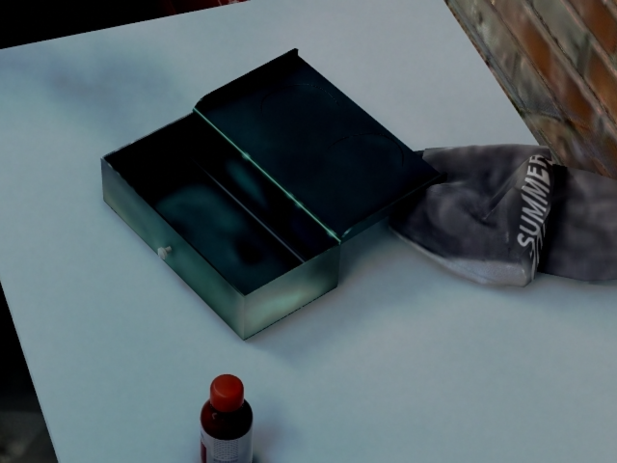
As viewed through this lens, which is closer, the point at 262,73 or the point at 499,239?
the point at 499,239

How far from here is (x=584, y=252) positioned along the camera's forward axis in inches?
67.07

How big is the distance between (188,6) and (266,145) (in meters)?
0.648

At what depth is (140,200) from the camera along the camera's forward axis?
5.591 ft

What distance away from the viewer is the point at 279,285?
163.6 cm

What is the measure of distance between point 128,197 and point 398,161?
27.6 cm

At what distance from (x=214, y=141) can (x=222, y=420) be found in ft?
1.290

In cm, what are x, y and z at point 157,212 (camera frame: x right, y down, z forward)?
(-14.9, -1.9, 168.5)

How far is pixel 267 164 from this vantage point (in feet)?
5.694

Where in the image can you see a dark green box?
(281, 127)

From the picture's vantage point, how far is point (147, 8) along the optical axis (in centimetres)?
249.7

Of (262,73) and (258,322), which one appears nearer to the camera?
(258,322)

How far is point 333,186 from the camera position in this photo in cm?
171.4

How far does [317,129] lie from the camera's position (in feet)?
5.804

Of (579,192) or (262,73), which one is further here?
(262,73)

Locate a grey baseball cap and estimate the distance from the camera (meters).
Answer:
[522, 231], 1.667 meters

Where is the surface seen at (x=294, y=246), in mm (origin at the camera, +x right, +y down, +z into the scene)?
(-14, 15, 1736)

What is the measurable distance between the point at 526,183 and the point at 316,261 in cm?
21.5

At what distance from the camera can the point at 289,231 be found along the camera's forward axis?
1.734 m
